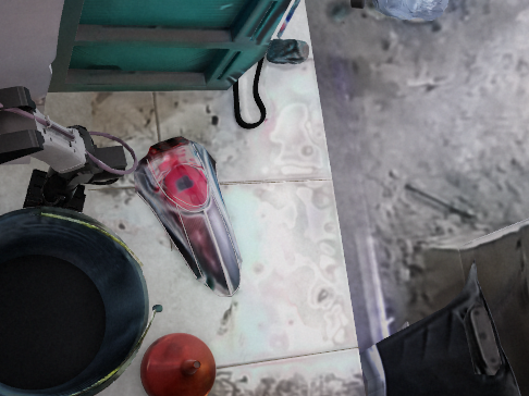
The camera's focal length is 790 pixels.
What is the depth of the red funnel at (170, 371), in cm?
158.0
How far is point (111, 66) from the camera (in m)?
1.687
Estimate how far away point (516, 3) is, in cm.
238.7
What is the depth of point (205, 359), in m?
1.595
